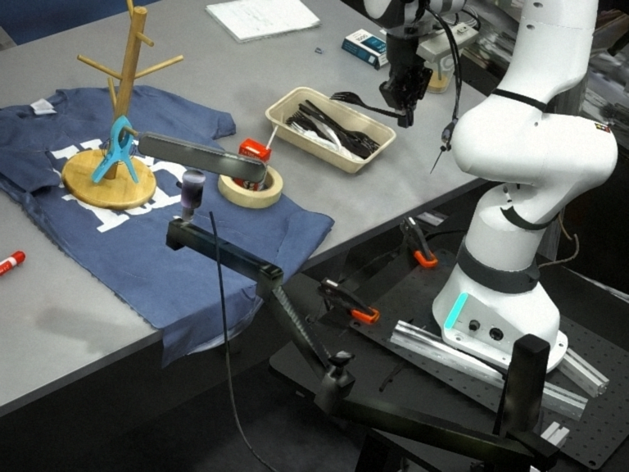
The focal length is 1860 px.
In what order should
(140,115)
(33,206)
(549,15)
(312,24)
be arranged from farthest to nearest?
(312,24) > (140,115) > (33,206) > (549,15)

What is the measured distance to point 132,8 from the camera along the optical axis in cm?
306.9

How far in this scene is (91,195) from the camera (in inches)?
124.49

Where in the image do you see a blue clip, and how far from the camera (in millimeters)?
(123, 151), 3141 millimeters

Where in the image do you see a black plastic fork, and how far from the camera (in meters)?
(353,98), 3.393 meters

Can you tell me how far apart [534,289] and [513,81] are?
0.360 meters

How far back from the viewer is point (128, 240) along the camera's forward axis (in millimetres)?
3106

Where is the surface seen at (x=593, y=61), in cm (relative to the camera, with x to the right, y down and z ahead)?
(59.4, -37.3, 396.4)

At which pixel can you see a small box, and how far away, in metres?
[368, 48], 3.755 metres

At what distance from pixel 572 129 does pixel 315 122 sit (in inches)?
32.64

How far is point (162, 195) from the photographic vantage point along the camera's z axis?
3226mm

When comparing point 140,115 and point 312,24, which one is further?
point 312,24

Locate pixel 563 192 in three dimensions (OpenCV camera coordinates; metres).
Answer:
(0.372, -0.066, 2.788)

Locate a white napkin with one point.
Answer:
(249, 20)

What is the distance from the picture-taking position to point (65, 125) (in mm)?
3333

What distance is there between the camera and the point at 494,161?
2.736 metres

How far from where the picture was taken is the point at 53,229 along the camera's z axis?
306.5 cm

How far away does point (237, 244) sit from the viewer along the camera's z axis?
10.376 ft

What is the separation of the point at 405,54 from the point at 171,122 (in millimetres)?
463

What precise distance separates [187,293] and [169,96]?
577 mm

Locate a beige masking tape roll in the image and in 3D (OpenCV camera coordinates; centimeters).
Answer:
(228, 189), at (-15.0, -8.1, 325.1)

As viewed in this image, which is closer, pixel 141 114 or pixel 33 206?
pixel 33 206
